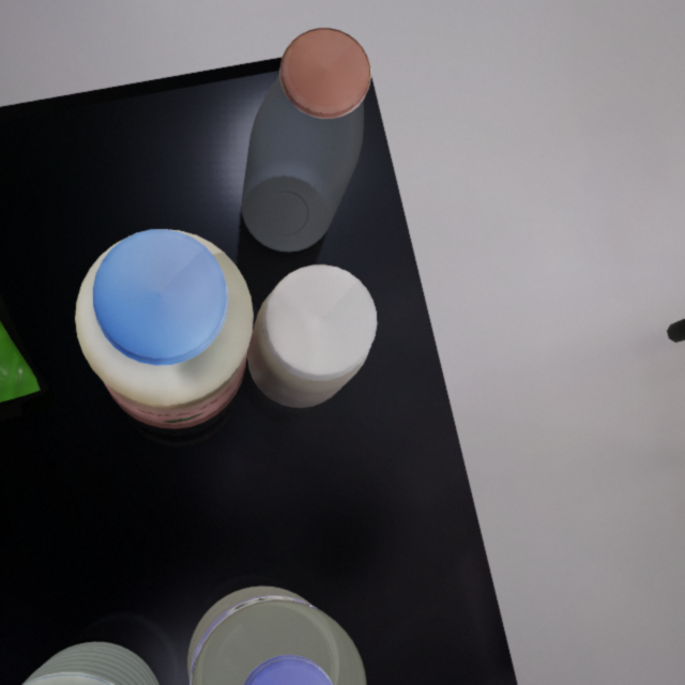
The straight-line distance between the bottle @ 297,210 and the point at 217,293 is 9.5 centimetres.
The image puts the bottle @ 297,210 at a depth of 50.9 centimetres.
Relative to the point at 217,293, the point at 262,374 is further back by 10.4 centimetres.
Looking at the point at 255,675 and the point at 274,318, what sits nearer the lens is the point at 255,675.
